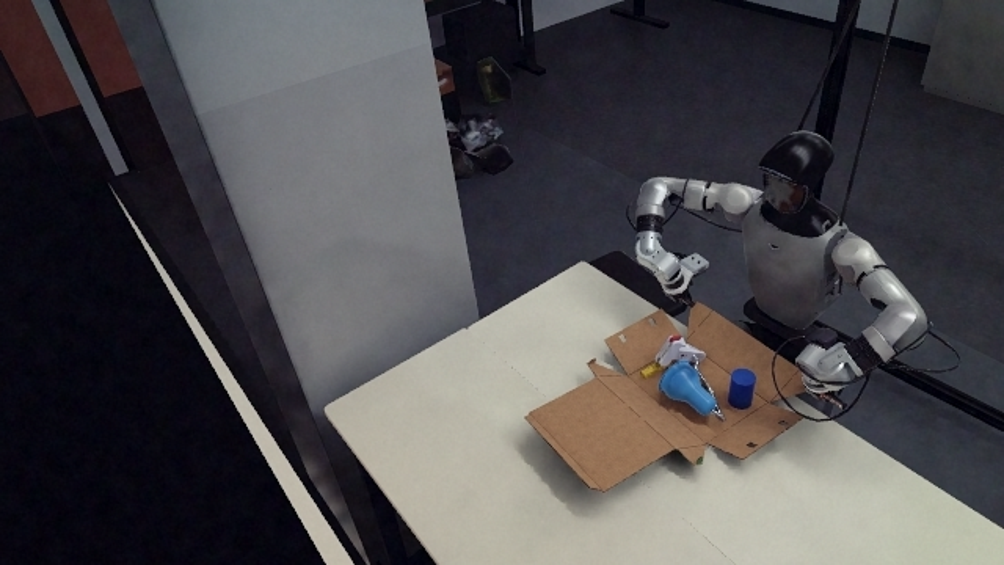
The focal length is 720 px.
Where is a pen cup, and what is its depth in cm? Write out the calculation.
Pixel: (736, 394)
Edges: (738, 409), (744, 369)
Size in the image = √((744 − 738)² + (409 − 369)²) = 40 px
True size ≈ 8.9 cm
Distance = focal length × true size / size in the image = 720 × 8.9 / 40 = 160.2 cm
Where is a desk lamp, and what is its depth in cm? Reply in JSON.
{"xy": [692, 393], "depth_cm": 151.5}
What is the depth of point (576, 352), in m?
1.732
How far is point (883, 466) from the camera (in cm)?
140.2
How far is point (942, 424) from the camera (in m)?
2.404
